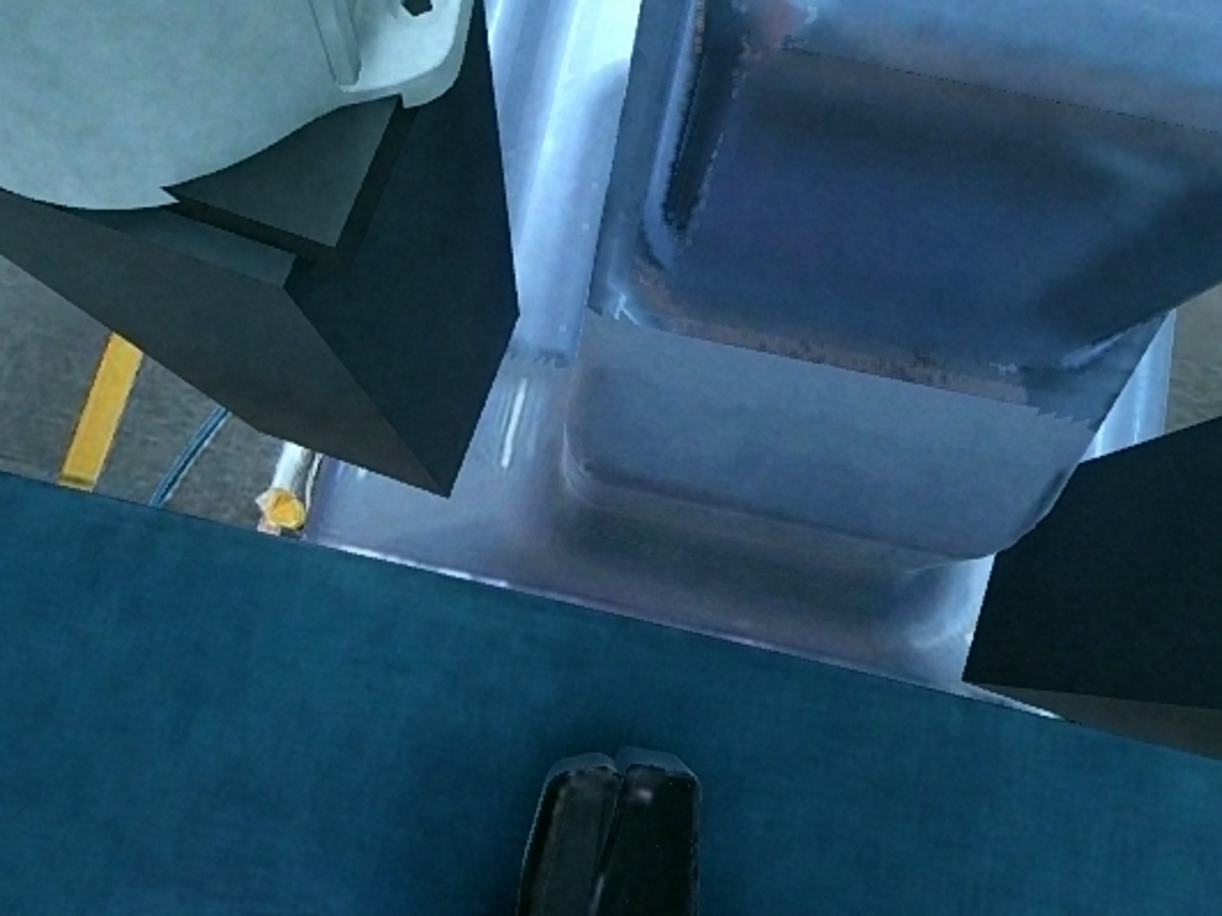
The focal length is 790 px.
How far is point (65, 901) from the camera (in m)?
0.186
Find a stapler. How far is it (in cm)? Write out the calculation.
Position in the image: (627, 861)
Edge pixels: (518, 904), (699, 905)
Span in the image = √((699 − 518)² + (905 − 904)²) = 181 px
Actual span ≈ 3.6 cm
Distance = focal length × actual span ÷ span in the image = 790 × 3.6 ÷ 181 = 15.7 cm
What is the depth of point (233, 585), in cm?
19.7
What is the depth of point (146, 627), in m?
0.196
